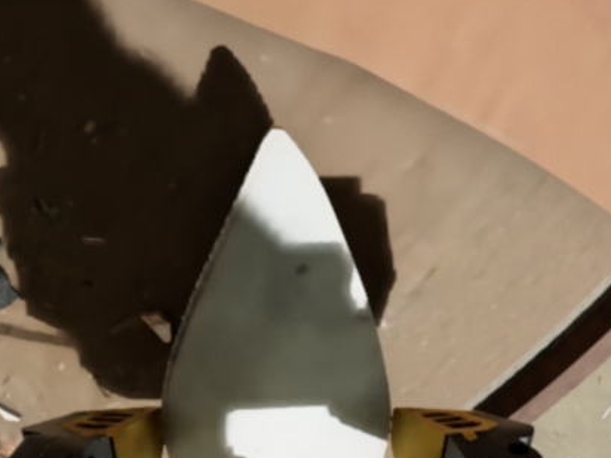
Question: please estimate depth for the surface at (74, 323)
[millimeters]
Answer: 188 mm

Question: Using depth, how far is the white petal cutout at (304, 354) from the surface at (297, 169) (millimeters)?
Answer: 61 mm

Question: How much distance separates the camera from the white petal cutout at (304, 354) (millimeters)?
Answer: 144 mm

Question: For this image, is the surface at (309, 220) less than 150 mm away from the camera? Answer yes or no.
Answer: Yes

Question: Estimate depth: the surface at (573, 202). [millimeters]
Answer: 180 mm

